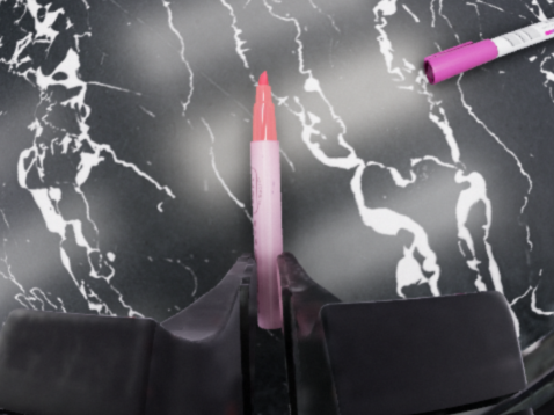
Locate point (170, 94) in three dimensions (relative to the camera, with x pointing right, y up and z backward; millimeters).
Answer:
(-49, 52, -165)

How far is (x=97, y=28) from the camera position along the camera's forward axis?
0.534ft

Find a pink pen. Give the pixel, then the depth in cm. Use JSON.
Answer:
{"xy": [268, 276], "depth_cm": 14.2}

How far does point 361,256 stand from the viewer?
169 mm

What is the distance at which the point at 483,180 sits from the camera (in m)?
0.167

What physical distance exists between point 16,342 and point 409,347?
0.139ft

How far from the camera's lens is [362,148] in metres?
0.166

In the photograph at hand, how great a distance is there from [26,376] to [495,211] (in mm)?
193

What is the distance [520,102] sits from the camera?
0.539 ft

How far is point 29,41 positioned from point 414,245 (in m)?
0.227

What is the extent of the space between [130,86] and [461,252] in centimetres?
17.9

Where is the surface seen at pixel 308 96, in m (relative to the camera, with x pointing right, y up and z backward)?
(0.014, 0.050, -0.165)

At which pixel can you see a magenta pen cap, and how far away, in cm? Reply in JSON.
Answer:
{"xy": [436, 73], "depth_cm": 15.3}

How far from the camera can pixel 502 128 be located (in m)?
0.165

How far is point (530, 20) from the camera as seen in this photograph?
16.1 cm

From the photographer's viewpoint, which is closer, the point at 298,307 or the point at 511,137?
the point at 298,307

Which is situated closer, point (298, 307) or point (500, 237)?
point (298, 307)

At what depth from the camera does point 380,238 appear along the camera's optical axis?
16.9 centimetres
